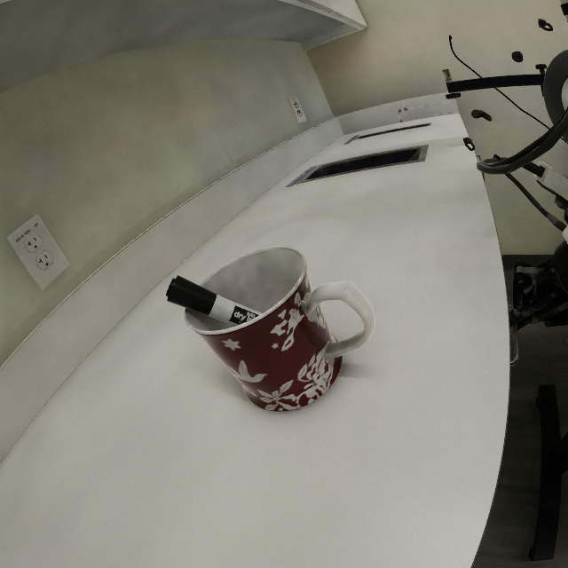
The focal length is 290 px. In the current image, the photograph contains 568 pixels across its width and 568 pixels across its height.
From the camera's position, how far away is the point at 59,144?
1.246ft

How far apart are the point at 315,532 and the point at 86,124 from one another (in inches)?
27.20

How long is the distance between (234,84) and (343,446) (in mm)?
940

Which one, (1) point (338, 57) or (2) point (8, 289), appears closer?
(2) point (8, 289)

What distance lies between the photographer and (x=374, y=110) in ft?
3.62

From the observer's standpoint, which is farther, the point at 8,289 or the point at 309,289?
the point at 8,289

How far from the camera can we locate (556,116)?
0.12 meters

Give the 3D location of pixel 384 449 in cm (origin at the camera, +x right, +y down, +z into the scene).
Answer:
(6.3, 10.3, 14.9)

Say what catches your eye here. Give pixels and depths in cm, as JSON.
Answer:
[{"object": "red mug", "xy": [285, 341], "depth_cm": 17.0}]

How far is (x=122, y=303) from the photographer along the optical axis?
48.7 cm

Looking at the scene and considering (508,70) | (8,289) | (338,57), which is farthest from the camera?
(338,57)

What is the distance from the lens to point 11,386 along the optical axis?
300 millimetres

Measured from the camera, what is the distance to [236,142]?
75.2cm

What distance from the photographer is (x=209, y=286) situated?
0.22 metres

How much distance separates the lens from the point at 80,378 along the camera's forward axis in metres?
0.37

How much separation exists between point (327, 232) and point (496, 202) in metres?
1.21

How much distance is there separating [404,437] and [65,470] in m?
0.36

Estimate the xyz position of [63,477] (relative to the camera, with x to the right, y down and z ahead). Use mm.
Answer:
(-255, 223, 205)
